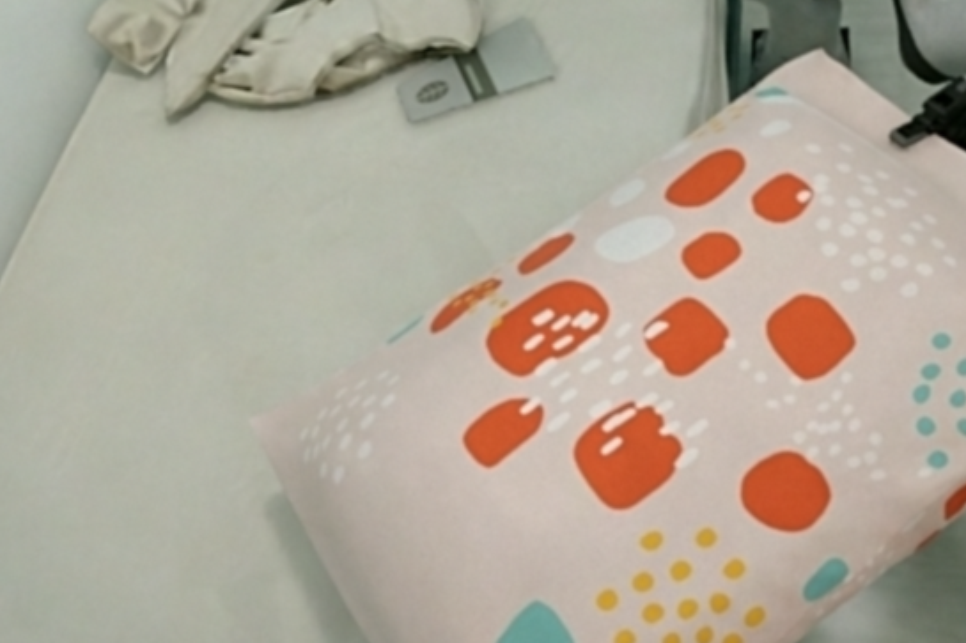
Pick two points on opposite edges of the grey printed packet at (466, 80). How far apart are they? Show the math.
Real span ≈ 20.6 cm
Edge pixels: (404, 112), (538, 45)
Apparent span = sqrt((538 - 404)^2 + (112 - 45)^2) = 150 px
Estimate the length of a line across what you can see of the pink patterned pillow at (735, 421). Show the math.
Real span ≈ 39.1 cm
Edge pixels: (591, 203), (852, 597)
Apparent span = sqrt((852 - 591)^2 + (597 - 203)^2) = 473 px
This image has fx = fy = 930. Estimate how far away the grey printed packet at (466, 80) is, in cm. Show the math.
Depth = focal length * real span / apparent span = 930 * 20.6 / 150 = 127.7 cm
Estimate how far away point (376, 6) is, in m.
1.319
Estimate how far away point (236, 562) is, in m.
0.980
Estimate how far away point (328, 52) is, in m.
1.300
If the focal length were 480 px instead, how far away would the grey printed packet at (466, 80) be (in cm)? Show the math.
Depth = focal length * real span / apparent span = 480 * 20.6 / 150 = 65.9 cm
